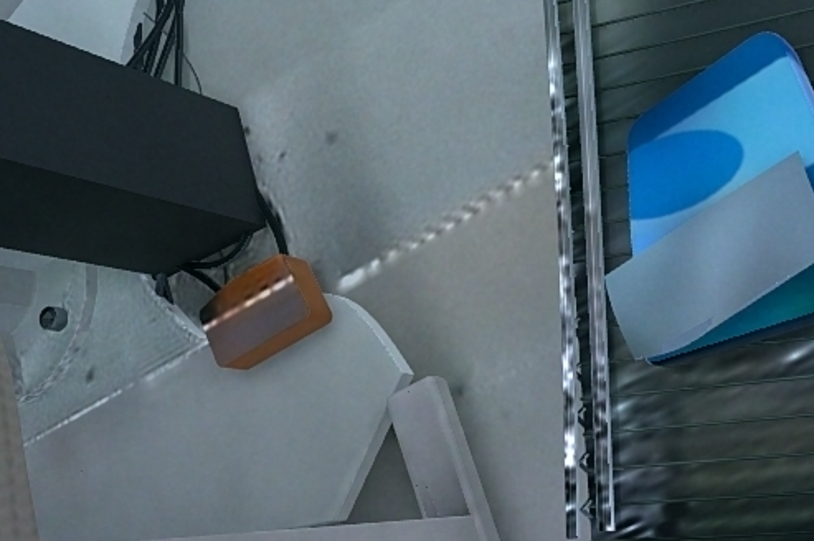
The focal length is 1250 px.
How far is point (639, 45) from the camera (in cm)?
61.9
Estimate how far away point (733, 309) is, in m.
0.527
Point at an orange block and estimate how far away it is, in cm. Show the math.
Location: (241, 305)
Edges: (208, 342), (316, 280)
Apparent size = sqrt((316 - 208)^2 + (342 - 280)^2) = 125 px
Physical size: about 12.4 cm
Depth = focal length * physical size / apparent size = 1250 * 12.4 / 125 = 124.0 cm
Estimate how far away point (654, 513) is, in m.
0.582
